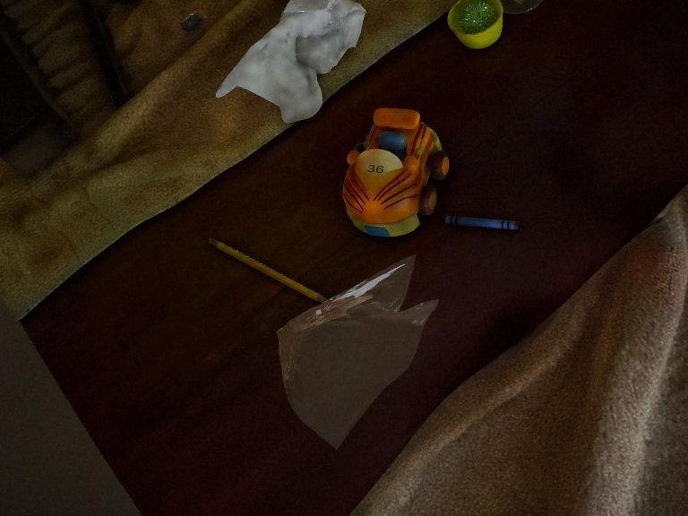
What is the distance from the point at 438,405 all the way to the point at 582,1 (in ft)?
1.569

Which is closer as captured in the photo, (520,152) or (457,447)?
(457,447)

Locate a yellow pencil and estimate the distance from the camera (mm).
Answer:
[282,279], 1131 mm

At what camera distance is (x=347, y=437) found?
102.6cm

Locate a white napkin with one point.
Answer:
[316, 34]

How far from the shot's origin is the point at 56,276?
1.225 meters

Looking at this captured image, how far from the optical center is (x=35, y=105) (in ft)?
4.144

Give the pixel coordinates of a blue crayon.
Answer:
[496, 222]

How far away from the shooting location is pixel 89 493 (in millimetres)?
1970

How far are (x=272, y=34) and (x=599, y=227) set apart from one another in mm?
416

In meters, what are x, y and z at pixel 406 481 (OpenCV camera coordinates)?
(0.054, 0.193, 0.971)

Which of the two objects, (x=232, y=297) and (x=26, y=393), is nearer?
(x=232, y=297)

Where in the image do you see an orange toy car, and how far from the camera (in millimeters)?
(386, 152), 1089 millimeters

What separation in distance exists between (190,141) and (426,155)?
28.7cm

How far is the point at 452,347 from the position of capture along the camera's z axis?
3.408 ft

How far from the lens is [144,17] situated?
1.369m

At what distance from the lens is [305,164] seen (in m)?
1.206

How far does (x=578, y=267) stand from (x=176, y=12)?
2.008ft

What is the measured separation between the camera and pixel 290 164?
3.980 feet

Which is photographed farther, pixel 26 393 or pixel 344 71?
pixel 26 393

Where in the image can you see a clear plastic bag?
[315, 343]

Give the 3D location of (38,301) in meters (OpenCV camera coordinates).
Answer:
(-0.330, 0.047, 1.217)
